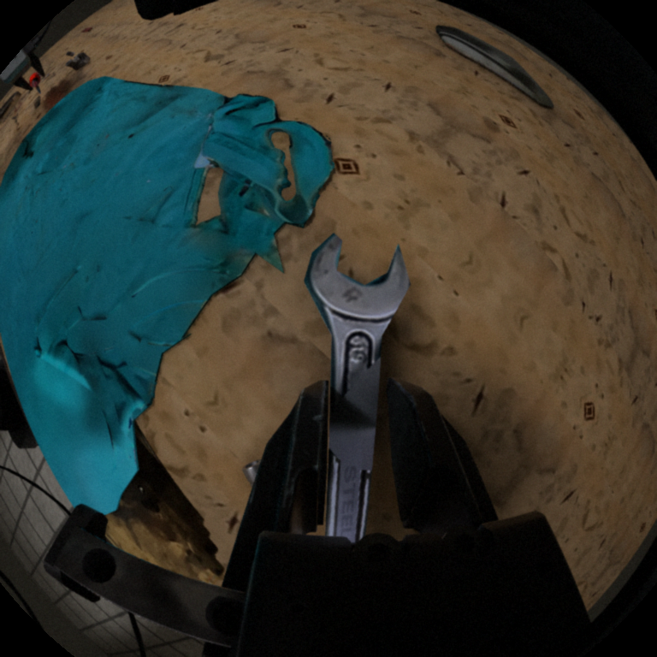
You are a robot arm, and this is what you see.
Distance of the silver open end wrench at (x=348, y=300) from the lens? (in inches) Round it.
About 4 in.
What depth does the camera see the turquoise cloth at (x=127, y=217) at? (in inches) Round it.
It's 6 in away.
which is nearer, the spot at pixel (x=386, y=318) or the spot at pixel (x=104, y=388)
The spot at pixel (x=386, y=318) is nearer the lens.
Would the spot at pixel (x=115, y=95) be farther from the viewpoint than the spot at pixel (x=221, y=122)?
Yes
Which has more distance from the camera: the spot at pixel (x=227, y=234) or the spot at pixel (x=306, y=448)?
The spot at pixel (x=227, y=234) is the farther one.
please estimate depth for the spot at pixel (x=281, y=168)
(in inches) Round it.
The spot at pixel (x=281, y=168) sits about 6 in away.
